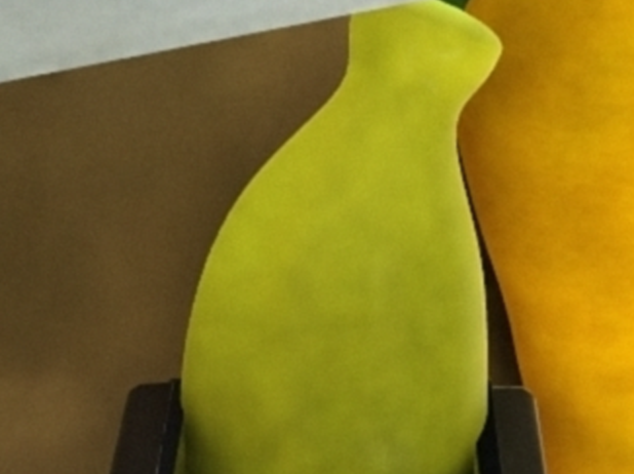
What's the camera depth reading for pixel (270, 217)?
approximately 15.1 centimetres
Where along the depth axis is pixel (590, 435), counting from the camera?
approximately 21.1 centimetres
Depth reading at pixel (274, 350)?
approximately 14.6 centimetres
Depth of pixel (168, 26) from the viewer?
approximately 8.1 centimetres
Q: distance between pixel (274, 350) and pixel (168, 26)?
approximately 6.9 centimetres
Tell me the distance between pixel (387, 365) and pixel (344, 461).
approximately 1.1 centimetres
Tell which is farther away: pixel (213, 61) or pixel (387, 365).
pixel (213, 61)
